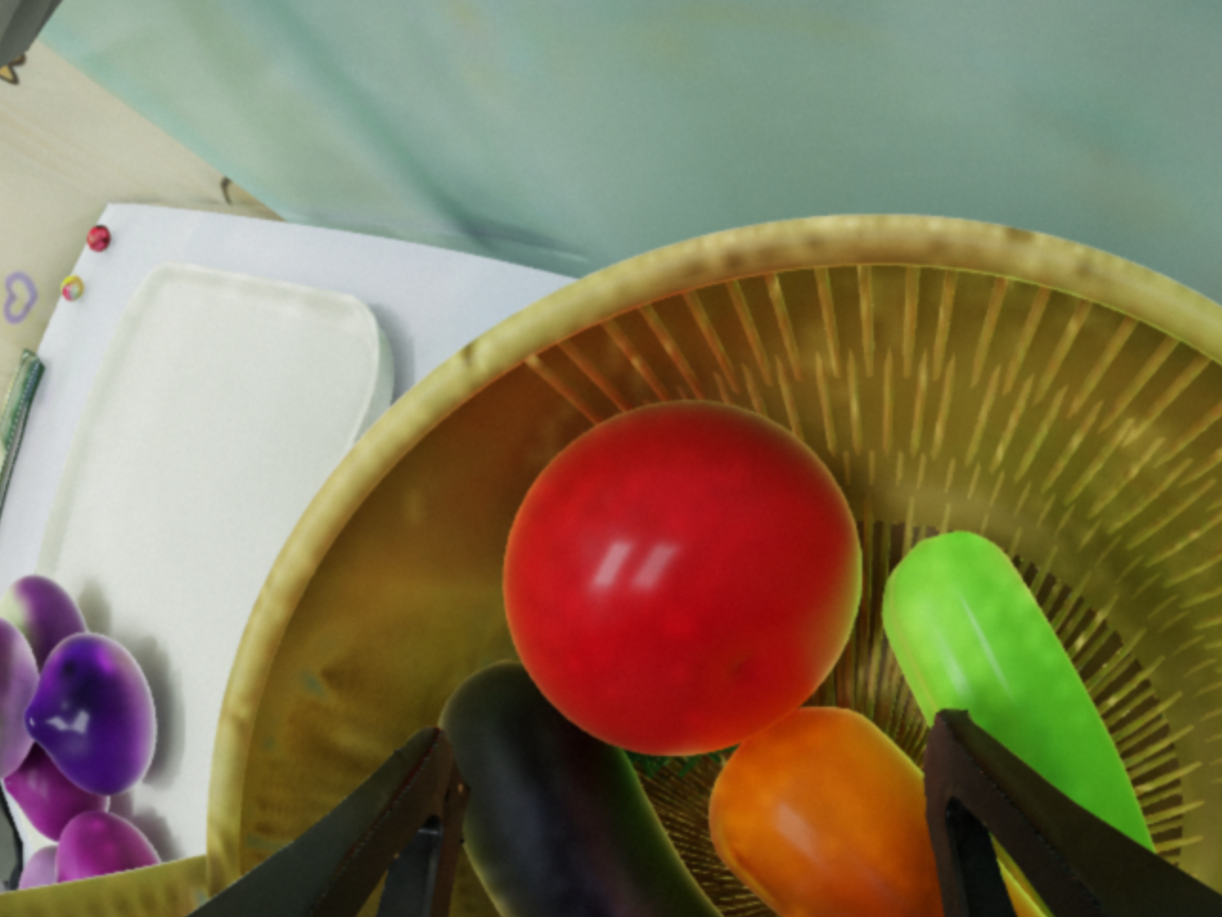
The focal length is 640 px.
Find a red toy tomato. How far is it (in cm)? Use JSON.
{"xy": [709, 529], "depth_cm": 9.8}
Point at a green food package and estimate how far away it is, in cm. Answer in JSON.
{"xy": [4, 438], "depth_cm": 38.8}
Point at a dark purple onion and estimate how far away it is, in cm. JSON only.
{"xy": [103, 719], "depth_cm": 18.7}
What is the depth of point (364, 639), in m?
0.13
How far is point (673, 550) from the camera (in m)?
0.10
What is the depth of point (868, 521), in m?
0.15
